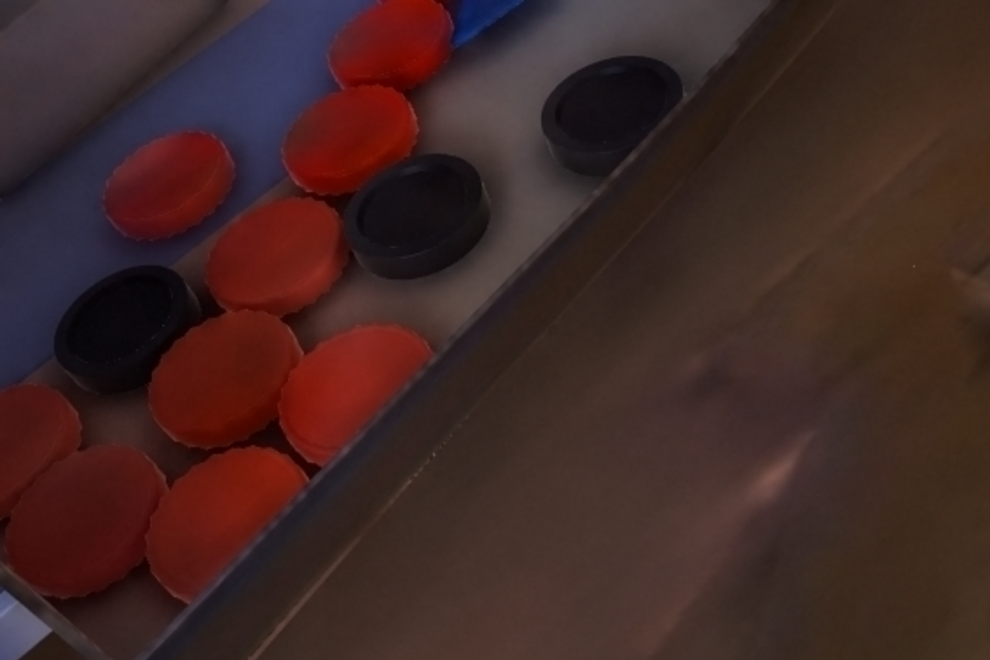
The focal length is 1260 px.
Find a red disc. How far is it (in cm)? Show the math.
Position in the image: (247, 365)
Edge pixels: (157, 420), (294, 338)
Size in the image = √((294 - 157)² + (420 - 338)²) = 160 px
Physical size ≈ 3.2 cm
Distance = focal length × physical size / size in the image = 1260 × 3.2 / 160 = 25.2 cm
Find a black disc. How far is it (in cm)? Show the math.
Position in the image: (407, 199)
Edge pixels: (352, 249), (483, 184)
Size in the image = √((483 - 352)² + (249 - 184)²) = 146 px
Physical size ≈ 3.1 cm
Distance = focal length × physical size / size in the image = 1260 × 3.1 / 146 = 26.8 cm
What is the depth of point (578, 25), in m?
0.307
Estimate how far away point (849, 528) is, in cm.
41.9
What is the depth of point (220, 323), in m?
0.267
